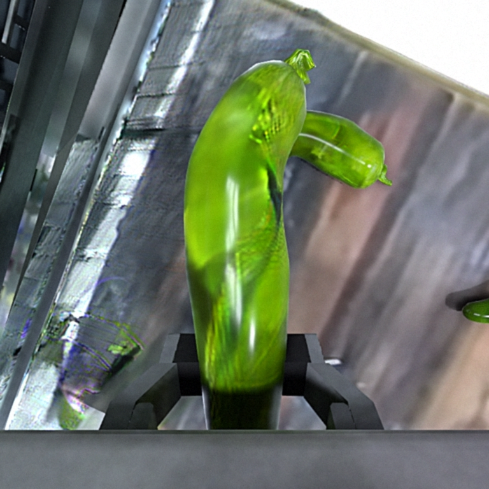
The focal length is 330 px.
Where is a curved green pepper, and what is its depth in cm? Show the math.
Location: (323, 135)
Edge pixels: (334, 178), (358, 126)
Size in pixels = sqrt((358 - 334)^2 + (178 - 126)^2) = 57 px
Actual size: about 4.2 cm
Depth = focal length * actual size / size in pixels = 330 * 4.2 / 57 = 24.3 cm
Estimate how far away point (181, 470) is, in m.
0.07
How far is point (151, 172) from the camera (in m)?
0.28
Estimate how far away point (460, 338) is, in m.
0.29
